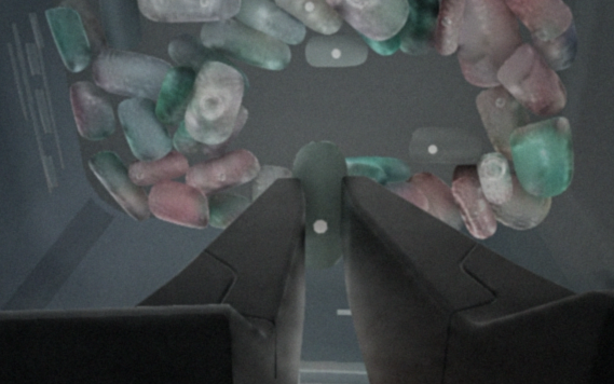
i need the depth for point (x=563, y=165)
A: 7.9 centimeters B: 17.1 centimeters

B: 17.1 centimeters

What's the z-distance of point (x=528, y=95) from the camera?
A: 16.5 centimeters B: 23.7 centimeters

A: 16.5 centimeters

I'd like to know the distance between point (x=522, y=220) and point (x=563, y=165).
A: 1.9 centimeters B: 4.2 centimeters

A: 1.9 centimeters

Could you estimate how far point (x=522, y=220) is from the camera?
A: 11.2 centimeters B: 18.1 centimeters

B: 18.1 centimeters

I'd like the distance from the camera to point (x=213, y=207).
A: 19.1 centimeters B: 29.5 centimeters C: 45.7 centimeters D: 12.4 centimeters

A: 19.1 centimeters

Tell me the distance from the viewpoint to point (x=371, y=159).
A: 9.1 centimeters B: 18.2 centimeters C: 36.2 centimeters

B: 18.2 centimeters

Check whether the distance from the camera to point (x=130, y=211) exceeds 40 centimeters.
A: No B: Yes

A: No

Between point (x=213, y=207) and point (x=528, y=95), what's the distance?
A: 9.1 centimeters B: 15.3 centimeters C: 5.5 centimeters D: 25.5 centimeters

A: 9.1 centimeters

